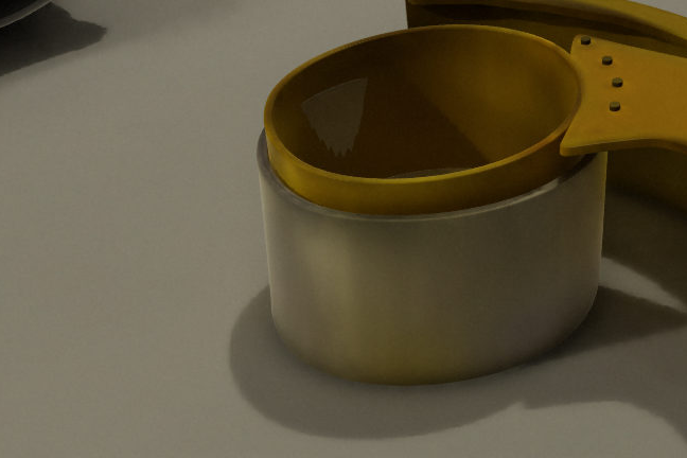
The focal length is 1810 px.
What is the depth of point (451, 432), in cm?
39.6
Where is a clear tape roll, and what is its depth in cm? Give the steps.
Position in the image: (458, 328)
Endpoints: (266, 252), (599, 276)
Size in the image = √((599 − 266)² + (276 − 252)²) = 334 px
True size ≈ 7.8 cm
Distance from the camera = focal length × true size / size in the image = 1810 × 7.8 / 334 = 42.3 cm
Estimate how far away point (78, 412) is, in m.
0.41
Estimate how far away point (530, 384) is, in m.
0.41
